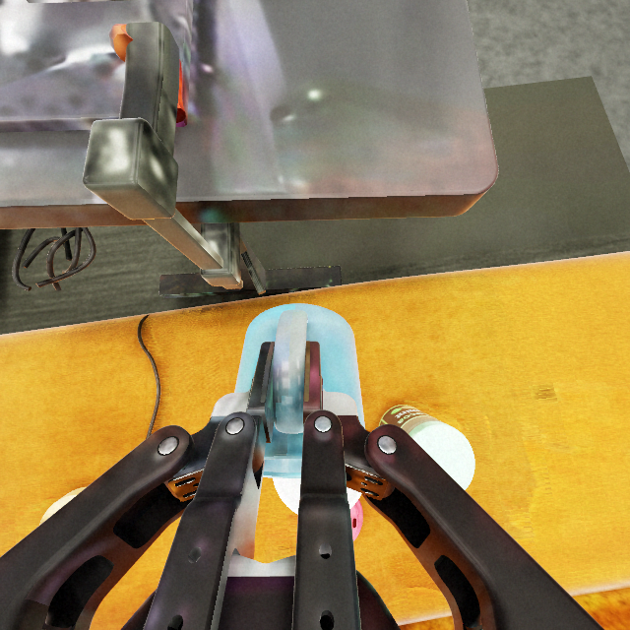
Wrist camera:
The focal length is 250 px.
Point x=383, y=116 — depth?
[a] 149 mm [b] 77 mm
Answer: a
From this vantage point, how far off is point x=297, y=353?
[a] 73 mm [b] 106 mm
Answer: b
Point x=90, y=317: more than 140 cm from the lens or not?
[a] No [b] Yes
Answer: a
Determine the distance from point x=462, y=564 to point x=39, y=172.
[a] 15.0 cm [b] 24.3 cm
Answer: b
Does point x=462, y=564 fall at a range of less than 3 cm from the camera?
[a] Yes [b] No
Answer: b
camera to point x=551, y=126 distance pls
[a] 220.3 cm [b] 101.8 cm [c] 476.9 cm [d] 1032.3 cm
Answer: b
